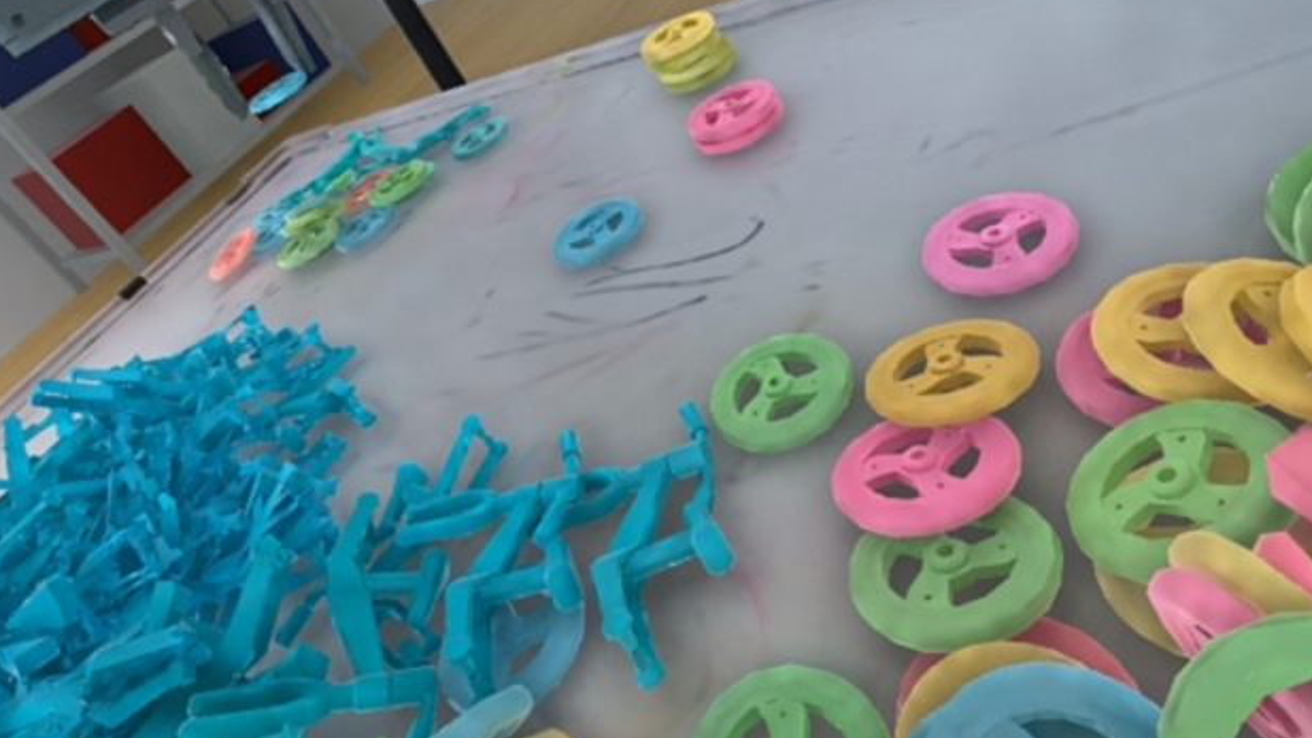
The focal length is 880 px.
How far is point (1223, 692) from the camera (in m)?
0.08
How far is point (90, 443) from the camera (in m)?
0.26
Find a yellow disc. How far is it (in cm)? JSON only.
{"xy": [991, 388], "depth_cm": 14.5}
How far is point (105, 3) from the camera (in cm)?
32.6
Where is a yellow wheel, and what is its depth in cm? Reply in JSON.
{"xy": [1217, 290], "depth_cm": 12.7}
